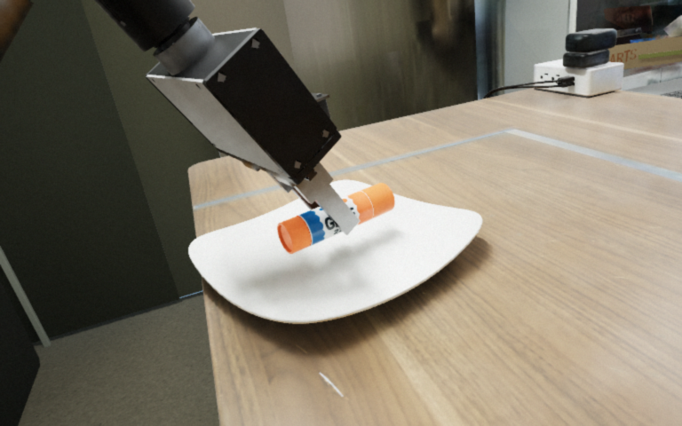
<question>Could you work out the distance between the orange glue stick near 303,231 and the black charger near 607,39? Reply in plain English.</question>
<answer>Just about 69.0 centimetres.</answer>
<question>Let me know the depth of the orange glue stick near 303,231. Reply in plain English.</question>
<answer>37.8 centimetres, roughly.</answer>
<question>does the black charger near 607,39 sit closer to the lens than the spot at pixel 21,285 does
Answer yes or no.</question>
<answer>yes</answer>
<question>Is the spot at pixel 638,263 further back in the scene than the spot at pixel 611,125? Answer yes or no.</question>
<answer>no</answer>
<question>Which is nearer in depth, the spot at pixel 210,254 or the spot at pixel 488,295? Reply in plain English.</question>
<answer>It's the spot at pixel 488,295.</answer>
<question>Is the spot at pixel 12,413 at a shallower depth than the spot at pixel 243,362? Answer yes or no.</question>
<answer>no</answer>
